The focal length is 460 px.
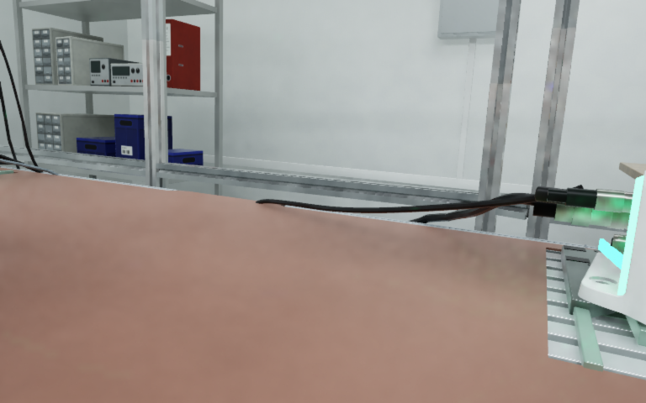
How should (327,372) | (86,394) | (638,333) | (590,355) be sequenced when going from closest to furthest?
(86,394) → (327,372) → (590,355) → (638,333)

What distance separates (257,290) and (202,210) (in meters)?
0.273

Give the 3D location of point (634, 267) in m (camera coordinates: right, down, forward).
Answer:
(0.188, 0.040, 0.279)

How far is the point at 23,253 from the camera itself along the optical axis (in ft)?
1.230

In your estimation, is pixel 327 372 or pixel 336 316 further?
pixel 336 316

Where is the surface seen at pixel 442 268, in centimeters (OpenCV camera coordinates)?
(9.9, 5.6, 38.6)

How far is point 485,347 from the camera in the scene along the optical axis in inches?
9.98

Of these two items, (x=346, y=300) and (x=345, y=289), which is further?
(x=345, y=289)

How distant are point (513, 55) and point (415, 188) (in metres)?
0.332

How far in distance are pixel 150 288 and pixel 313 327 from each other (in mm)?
122

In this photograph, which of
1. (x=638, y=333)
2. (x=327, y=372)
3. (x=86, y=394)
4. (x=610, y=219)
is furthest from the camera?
(x=610, y=219)

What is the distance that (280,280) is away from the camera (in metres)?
0.340

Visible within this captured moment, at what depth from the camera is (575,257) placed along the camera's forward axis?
1.319 ft

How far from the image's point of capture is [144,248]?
0.405m

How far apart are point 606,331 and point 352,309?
0.530ft

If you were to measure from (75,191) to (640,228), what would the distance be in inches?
26.10

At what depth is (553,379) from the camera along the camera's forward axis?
22.4cm

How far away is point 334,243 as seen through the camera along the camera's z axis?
44.5 cm

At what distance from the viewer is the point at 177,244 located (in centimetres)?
41.9

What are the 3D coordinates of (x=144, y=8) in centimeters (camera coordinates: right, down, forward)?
(-47.4, -51.2, 122.9)

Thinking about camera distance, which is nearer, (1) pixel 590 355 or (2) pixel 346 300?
(1) pixel 590 355

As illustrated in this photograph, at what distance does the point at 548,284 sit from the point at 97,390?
0.322 meters

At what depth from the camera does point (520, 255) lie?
433 millimetres
